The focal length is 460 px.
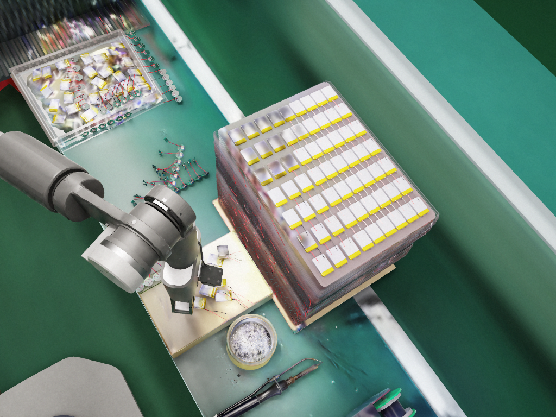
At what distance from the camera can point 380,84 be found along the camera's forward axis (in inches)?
45.48

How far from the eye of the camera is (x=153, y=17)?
1.165 meters

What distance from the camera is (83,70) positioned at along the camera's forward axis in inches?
40.26

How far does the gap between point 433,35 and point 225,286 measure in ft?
2.960

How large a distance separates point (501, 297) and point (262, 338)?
1.650ft

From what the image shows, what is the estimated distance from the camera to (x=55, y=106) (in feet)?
3.233

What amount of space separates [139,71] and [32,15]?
0.283 m

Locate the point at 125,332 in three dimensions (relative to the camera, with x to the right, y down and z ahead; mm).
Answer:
(-513, 415, 1534)

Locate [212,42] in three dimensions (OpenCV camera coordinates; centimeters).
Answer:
(-16.6, -42.2, 115.9)

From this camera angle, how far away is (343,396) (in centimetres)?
81.2

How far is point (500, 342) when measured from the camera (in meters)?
0.893

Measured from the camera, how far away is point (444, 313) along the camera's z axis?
0.908 metres

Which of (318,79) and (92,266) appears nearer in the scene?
(318,79)

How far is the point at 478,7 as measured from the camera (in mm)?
1312

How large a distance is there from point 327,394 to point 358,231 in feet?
1.073

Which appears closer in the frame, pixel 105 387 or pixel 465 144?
pixel 465 144

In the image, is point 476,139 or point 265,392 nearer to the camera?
point 265,392
